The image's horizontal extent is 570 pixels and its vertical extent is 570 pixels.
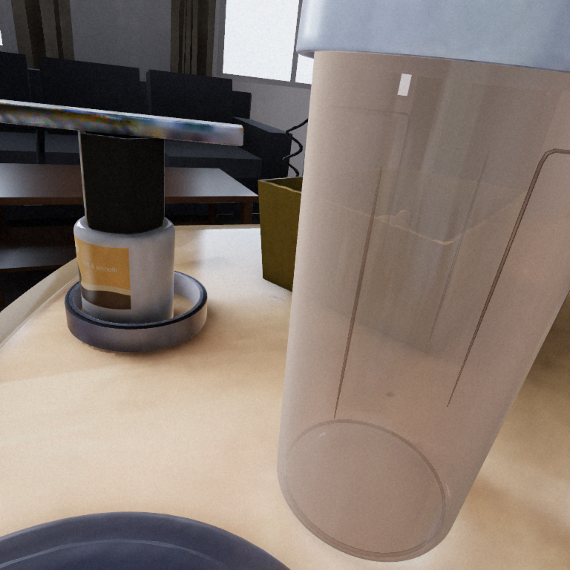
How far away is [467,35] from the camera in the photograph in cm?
7.1

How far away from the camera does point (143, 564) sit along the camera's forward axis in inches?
4.56

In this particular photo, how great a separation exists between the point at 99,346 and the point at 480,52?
0.22 metres

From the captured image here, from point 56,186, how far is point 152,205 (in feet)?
5.39

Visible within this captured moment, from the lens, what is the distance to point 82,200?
1552 mm

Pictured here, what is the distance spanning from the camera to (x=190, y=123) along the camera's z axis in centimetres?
20.7

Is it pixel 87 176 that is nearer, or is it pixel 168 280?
pixel 87 176

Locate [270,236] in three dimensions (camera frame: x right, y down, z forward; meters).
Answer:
(-0.010, -0.034, 0.304)

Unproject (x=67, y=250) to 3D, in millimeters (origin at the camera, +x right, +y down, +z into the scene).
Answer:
(-889, -141, 1779)

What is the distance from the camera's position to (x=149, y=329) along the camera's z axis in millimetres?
227

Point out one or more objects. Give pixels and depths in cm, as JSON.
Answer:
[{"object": "black hexagonal cup", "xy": [133, 166], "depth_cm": 20.4}]

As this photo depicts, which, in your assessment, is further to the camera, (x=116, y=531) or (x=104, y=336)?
(x=104, y=336)

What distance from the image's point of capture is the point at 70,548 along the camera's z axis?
0.385 feet

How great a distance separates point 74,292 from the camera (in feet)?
0.82

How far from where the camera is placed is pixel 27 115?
197 millimetres

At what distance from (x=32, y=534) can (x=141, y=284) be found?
127 millimetres

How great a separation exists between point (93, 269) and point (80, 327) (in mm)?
33

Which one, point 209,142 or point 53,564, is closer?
point 53,564
